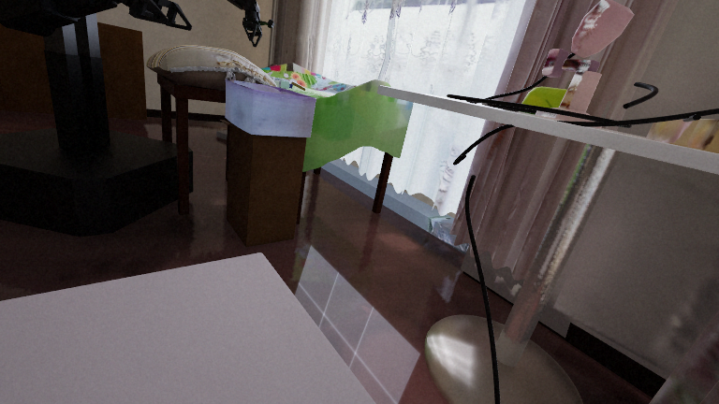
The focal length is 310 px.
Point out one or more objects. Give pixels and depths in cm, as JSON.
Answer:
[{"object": "striped cushion", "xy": [215, 73], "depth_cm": 120.1}, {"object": "stool", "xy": [182, 98], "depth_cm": 122.8}, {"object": "brown stand", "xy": [253, 180], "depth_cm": 116.2}, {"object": "lavender storage box", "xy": [259, 107], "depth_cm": 105.7}]

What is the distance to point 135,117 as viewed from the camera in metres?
2.666

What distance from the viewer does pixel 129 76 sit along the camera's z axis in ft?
8.302

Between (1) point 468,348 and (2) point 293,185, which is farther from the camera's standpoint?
(2) point 293,185

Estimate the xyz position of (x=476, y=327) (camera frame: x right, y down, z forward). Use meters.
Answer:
(0.374, 0.401, 0.993)

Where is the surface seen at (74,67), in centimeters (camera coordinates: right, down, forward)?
(-102.5, -48.3, 112.1)

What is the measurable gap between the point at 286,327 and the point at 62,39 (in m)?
1.327

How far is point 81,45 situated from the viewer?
3.809ft

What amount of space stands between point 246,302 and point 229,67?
106.9 centimetres

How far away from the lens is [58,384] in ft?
1.064

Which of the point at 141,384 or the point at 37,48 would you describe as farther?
the point at 37,48

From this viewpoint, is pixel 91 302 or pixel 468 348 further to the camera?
pixel 468 348

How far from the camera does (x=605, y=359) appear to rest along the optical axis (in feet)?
3.284

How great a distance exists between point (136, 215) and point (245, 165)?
47.6 centimetres

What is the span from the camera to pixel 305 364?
0.402 metres

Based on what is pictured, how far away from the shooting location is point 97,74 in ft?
3.983

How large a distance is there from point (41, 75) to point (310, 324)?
9.955 feet

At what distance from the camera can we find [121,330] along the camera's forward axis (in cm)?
39.8
